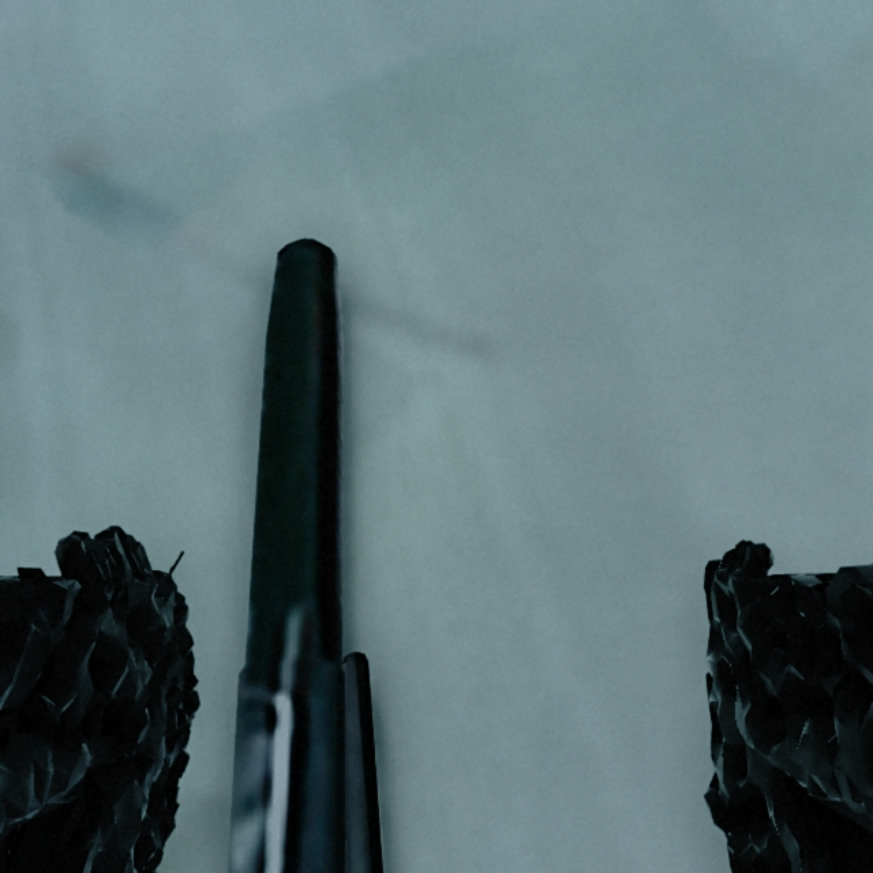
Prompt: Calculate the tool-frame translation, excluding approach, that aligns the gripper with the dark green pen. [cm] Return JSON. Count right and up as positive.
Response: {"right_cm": -1.3, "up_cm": -1.6}

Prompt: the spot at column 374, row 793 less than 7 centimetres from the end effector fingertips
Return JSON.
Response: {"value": true}

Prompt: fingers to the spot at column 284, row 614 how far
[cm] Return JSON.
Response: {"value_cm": 3.0}

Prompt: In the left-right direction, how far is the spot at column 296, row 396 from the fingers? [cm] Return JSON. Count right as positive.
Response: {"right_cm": -1.7}

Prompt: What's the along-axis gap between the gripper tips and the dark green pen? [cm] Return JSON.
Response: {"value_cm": 1.6}

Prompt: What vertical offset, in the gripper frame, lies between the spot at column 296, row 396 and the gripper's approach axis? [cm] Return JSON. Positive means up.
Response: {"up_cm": 1.3}

